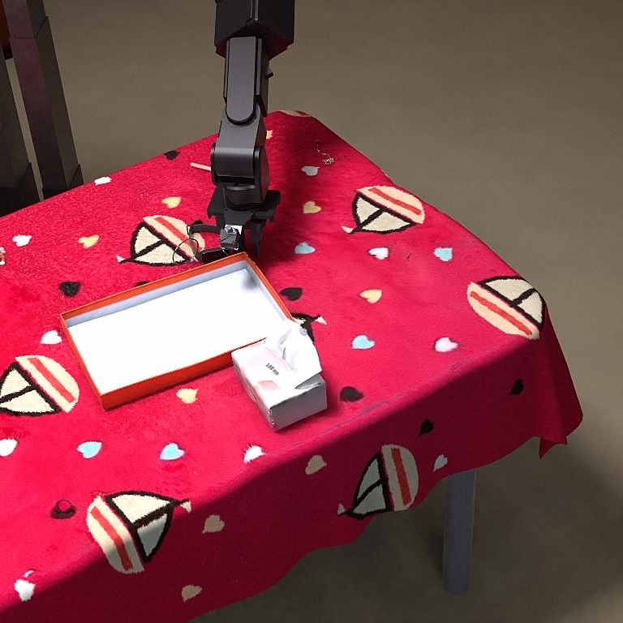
In this picture, how far from the camera is the orange cardboard tray located at (189, 313) in metres? Just the number.

1.90

Is the spot at pixel (56, 289) more than 1 m from where the picture was taken? Answer yes or no.

Yes.

Which is nearest the camera out of the spot at pixel (424, 461) and the spot at pixel (110, 67)?

spot at pixel (424, 461)

How far off is the spot at pixel (283, 200) from whoever took this picture in metres? Just the number.

2.11

